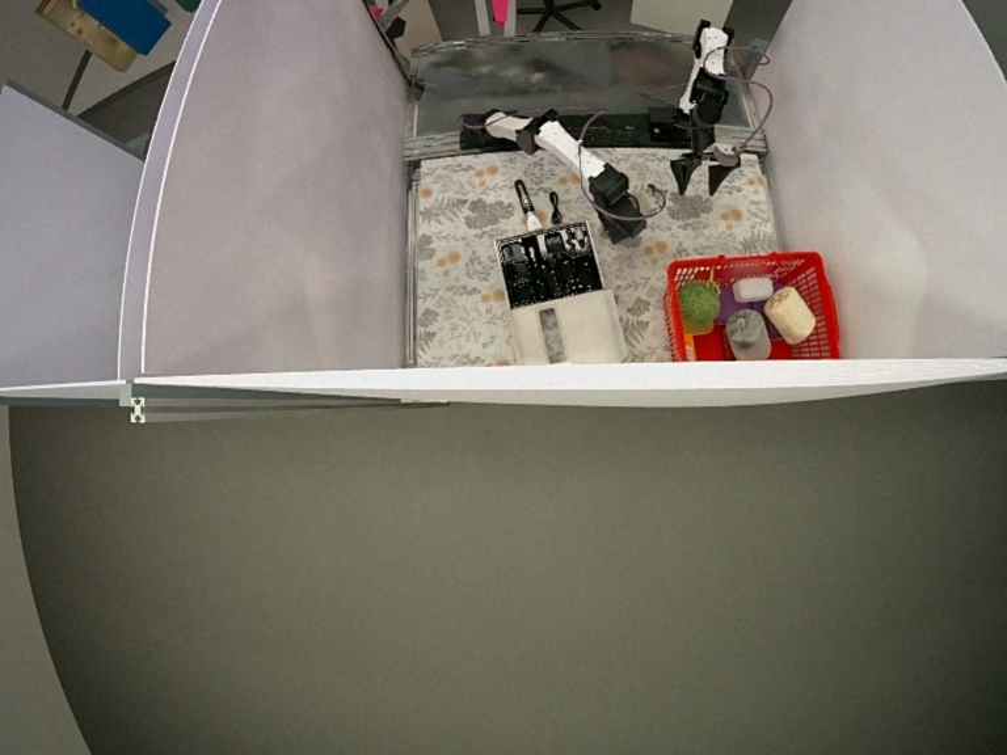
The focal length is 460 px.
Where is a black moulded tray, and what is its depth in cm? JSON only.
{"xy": [538, 283], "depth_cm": 129.2}
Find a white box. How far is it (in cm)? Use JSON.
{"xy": [568, 317], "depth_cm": 122.8}
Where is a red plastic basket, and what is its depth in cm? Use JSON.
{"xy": [833, 336], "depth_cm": 97.4}
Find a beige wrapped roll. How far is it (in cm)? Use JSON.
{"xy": [779, 311], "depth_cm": 101.1}
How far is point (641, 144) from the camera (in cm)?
128.9
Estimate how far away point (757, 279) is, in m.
1.101
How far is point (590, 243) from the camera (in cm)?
123.6
